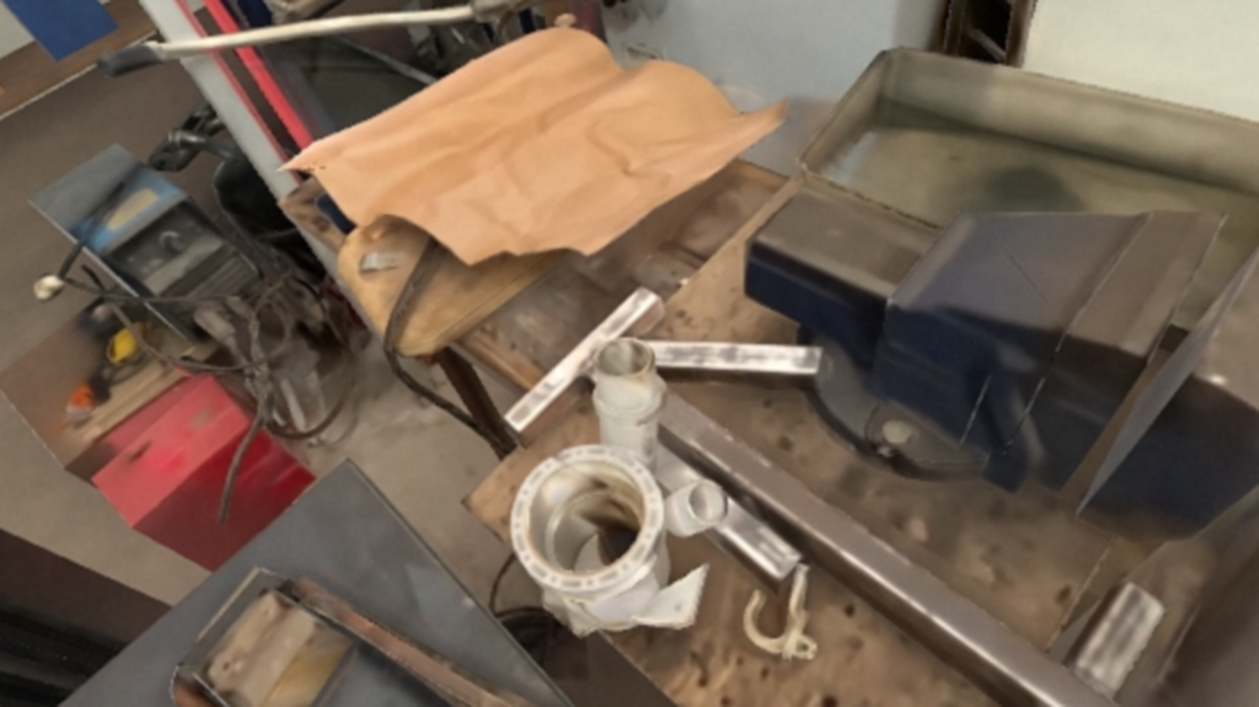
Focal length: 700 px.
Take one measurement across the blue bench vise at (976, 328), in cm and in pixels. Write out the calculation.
Physical size ≈ 14.8 cm
Edges: (965, 480), (986, 212)
Size in pixels = √((986 - 965)² + (480 - 212)²) = 269 px
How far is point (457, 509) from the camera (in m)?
1.290
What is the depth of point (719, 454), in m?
0.400
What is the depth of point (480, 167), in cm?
64.6
